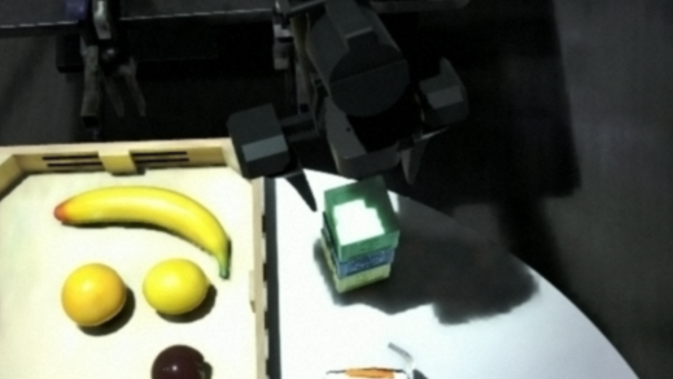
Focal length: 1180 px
The depth of the surface at (64, 0) is one hundred twenty-four centimetres.
The range from the camera to the dark fruit @ (187, 375) is one hundred eight centimetres.
Relative to the camera, the surface at (512, 370) sits at a depth of one hundred thirteen centimetres.
The photo places the surface at (623, 183) at a depth of one hundred ninety-five centimetres.
Measured from the camera, the yellow-orange fruit @ (92, 282) is one hundred ten centimetres away.
The camera sees the surface at (437, 348) at a depth of one hundred fourteen centimetres.
The photo places the green block @ (368, 204) at a depth of one hundred two centimetres.
From the lens, the yellow banana @ (105, 204) is about one hundred fifteen centimetres away.
